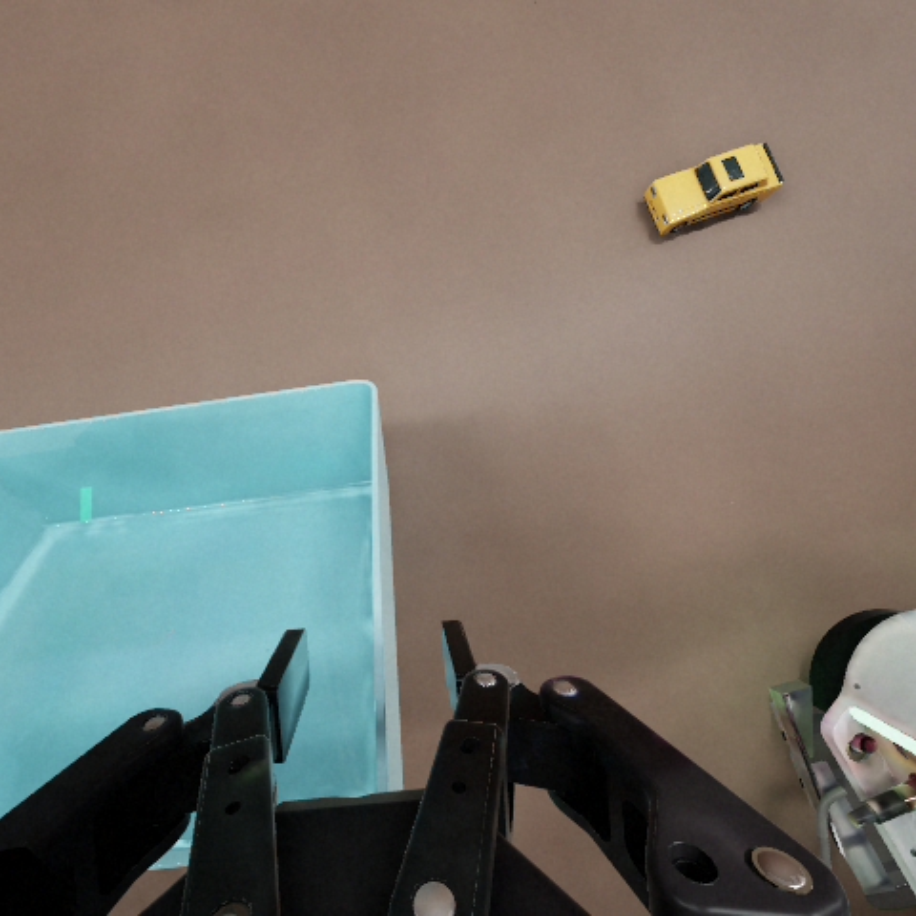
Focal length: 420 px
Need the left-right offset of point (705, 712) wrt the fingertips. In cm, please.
Right 27.8 cm.
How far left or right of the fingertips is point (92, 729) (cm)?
Left 17.2 cm.
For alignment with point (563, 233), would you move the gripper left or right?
Right.
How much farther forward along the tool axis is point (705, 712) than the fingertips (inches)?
Approximately 7.9 in.
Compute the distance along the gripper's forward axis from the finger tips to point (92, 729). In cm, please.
Approximately 9.4 cm.
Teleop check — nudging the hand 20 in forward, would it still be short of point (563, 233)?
No.
